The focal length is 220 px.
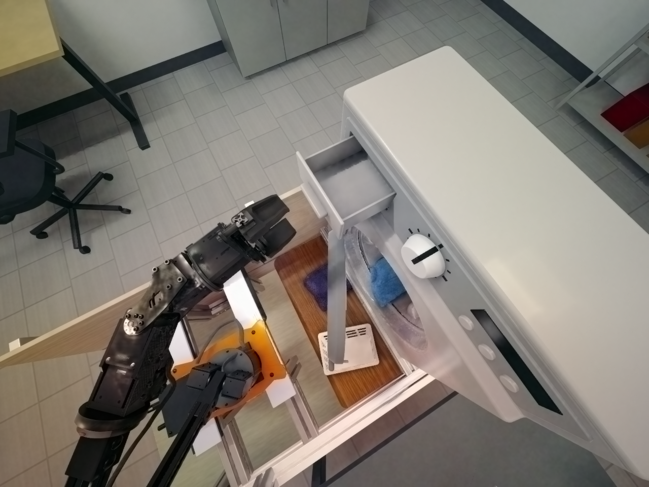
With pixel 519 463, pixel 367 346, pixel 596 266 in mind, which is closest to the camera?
pixel 596 266

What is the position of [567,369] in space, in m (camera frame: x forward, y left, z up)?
(0.157, -0.171, -0.089)

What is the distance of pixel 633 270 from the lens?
177 millimetres

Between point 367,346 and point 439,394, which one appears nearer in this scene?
point 367,346

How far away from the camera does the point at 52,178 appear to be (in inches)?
49.61

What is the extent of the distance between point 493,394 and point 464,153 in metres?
0.25

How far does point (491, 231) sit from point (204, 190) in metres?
1.92

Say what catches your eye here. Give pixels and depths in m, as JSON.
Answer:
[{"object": "washing machine dial", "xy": [431, 262], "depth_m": 0.215}, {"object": "washing machine door", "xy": [338, 332], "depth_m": 0.314}]

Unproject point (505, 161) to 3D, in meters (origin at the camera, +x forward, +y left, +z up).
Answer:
(0.208, -0.168, 0.077)

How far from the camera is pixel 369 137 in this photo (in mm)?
234

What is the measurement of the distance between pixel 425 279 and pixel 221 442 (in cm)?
59.6

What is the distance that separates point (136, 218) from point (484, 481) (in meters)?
2.28

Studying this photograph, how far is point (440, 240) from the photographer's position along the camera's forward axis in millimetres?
206

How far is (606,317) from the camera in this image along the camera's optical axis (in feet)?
0.55

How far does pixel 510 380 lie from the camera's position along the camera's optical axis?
0.689 feet

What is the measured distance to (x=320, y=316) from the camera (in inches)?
24.59

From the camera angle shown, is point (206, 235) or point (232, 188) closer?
point (206, 235)

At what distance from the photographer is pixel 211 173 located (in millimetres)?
1772
